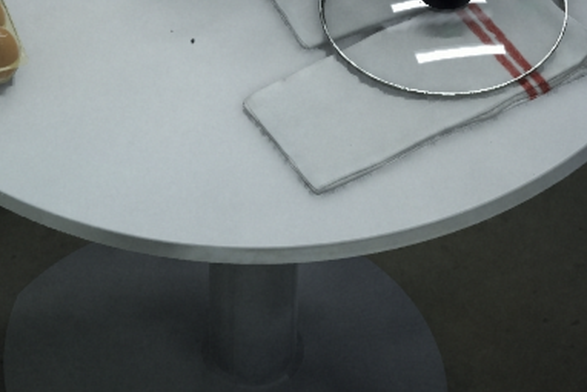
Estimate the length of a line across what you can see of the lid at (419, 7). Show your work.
True span ~ 24.5 cm
Edges: (320, 7), (568, 7)
Span in pixels = 568 - 320 = 248 px
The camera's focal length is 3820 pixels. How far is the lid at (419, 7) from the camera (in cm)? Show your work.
Distance = focal length * true span / span in pixels = 3820 * 24.5 / 248 = 377.4 cm
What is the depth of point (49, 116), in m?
3.700
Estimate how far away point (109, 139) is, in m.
3.678
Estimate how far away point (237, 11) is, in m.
3.793
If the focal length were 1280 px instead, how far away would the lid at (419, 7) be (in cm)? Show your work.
Distance = focal length * true span / span in pixels = 1280 * 24.5 / 248 = 126.5 cm
